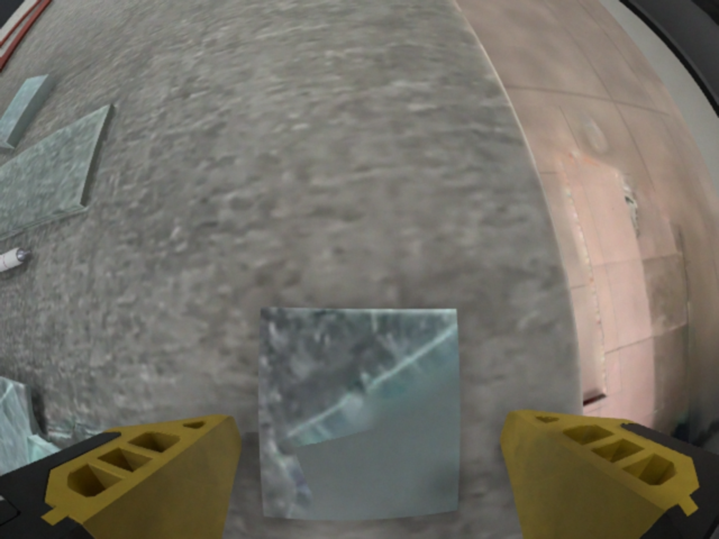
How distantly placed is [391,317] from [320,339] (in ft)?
0.075

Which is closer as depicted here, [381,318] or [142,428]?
[142,428]

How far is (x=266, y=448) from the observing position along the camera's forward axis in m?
0.089

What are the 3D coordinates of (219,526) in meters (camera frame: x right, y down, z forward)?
(-0.039, 0.072, 0.063)

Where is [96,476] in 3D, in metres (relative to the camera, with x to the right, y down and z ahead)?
(-0.056, 0.044, 0.040)

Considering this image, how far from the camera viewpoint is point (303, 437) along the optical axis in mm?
89

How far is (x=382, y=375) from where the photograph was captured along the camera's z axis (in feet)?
0.306

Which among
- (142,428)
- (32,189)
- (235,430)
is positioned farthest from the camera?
(32,189)

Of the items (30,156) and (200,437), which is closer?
(200,437)

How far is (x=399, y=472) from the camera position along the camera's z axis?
8.6 centimetres

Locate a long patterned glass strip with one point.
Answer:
[28, 188]

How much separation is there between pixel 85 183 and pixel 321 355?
5.69 inches

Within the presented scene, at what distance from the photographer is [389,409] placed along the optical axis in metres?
0.091

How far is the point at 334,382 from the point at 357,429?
0.017 m

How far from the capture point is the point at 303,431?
0.090 meters

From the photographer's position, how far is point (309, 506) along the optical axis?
0.275 ft

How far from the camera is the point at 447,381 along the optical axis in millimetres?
92
